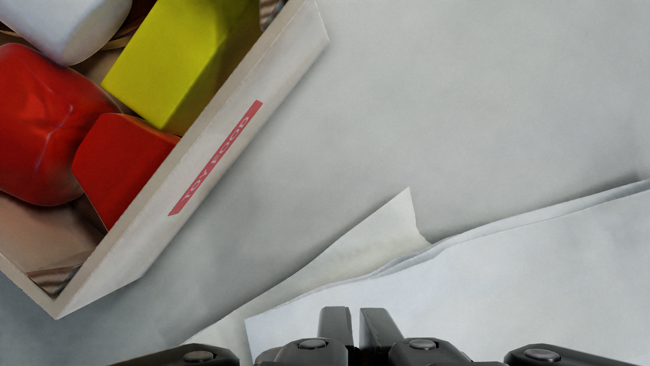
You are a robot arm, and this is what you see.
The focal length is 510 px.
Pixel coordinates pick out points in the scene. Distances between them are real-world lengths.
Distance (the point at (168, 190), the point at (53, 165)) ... 5.0 centimetres
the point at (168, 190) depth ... 16.7 centimetres
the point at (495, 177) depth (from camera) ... 20.9 centimetres
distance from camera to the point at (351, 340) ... 9.9 centimetres
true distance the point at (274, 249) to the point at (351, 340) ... 12.4 centimetres
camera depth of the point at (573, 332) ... 19.7 centimetres
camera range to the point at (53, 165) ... 18.3 centimetres
